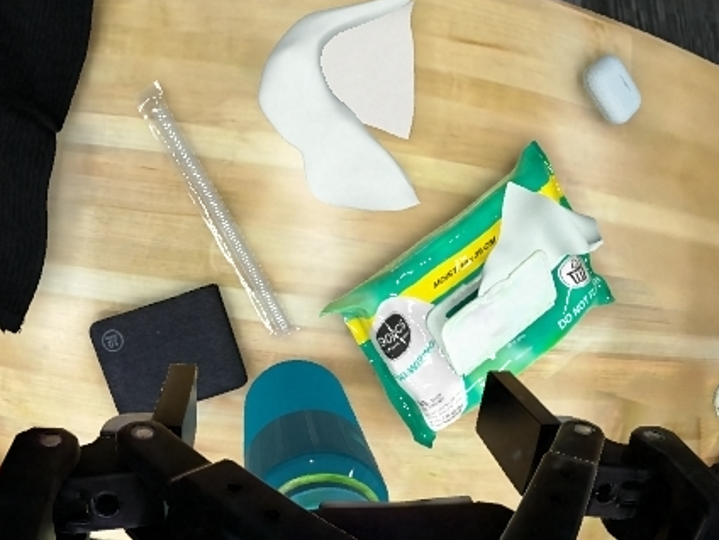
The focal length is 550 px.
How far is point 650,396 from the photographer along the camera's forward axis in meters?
0.567

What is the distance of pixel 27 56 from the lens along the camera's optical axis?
36.8 cm

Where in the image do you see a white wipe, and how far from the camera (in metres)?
(341,90), 0.438 metres

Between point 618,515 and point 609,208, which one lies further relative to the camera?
point 609,208

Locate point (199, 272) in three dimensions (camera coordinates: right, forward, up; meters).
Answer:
(-0.134, 0.444, -0.002)

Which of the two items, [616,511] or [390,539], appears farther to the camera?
[616,511]

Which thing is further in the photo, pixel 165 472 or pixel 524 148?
pixel 524 148

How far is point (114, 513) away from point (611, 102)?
510mm

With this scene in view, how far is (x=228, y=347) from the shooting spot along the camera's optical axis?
17.48 inches

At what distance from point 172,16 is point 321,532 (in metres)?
0.438

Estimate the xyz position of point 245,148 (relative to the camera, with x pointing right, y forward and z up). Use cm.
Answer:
(-9.3, 43.3, 10.0)

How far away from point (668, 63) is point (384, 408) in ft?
1.536

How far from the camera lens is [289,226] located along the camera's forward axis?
0.452m

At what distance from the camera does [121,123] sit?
40.9cm

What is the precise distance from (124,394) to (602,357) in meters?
0.474

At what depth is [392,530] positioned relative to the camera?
8.5cm

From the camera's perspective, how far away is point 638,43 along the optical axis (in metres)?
0.491

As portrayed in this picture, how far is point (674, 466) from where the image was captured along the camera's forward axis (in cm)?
10.4
